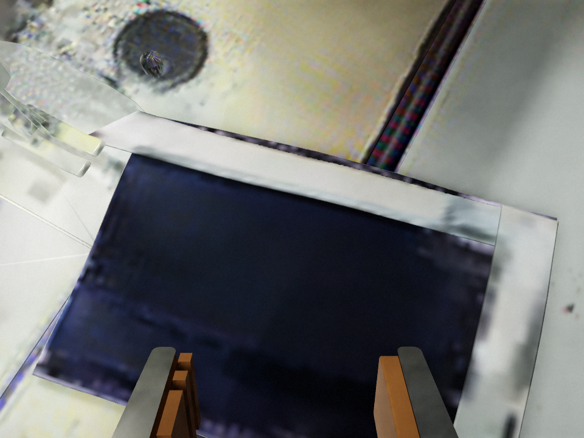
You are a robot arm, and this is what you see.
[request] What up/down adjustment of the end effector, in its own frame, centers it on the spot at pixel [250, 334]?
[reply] down: 0.011 m
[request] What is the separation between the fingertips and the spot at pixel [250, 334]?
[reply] roughly 0.029 m
